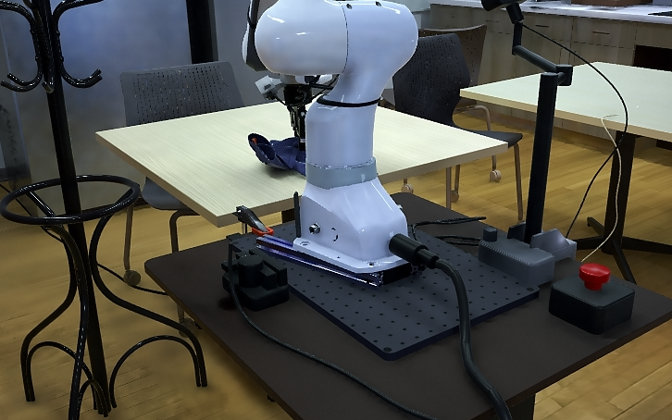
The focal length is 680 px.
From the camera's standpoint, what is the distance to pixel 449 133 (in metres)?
2.05

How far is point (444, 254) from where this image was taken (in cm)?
115.9

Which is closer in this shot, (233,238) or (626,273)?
(233,238)

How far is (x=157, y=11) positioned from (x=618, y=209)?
87.50 inches

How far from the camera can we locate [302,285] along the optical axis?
106.4cm

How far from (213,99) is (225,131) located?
0.48 metres

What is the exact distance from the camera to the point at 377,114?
2298 millimetres

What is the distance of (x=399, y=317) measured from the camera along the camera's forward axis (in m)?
0.97

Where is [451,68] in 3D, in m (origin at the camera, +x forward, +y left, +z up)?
(3.081, -0.523, 0.641)

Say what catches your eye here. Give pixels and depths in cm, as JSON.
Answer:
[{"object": "gray chair", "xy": [230, 81], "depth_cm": 257.5}, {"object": "black coat rack", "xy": [105, 398], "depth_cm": 187.4}]

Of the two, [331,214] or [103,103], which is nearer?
[331,214]

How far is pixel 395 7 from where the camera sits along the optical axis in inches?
40.86

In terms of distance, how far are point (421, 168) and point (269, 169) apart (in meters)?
0.40

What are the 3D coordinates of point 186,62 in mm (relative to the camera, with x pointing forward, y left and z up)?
(3337, 733, 725)

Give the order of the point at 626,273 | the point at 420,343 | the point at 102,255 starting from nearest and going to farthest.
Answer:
1. the point at 420,343
2. the point at 626,273
3. the point at 102,255

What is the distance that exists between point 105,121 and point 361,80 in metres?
2.43

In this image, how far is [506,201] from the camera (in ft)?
11.36

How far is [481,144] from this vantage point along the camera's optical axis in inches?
76.01
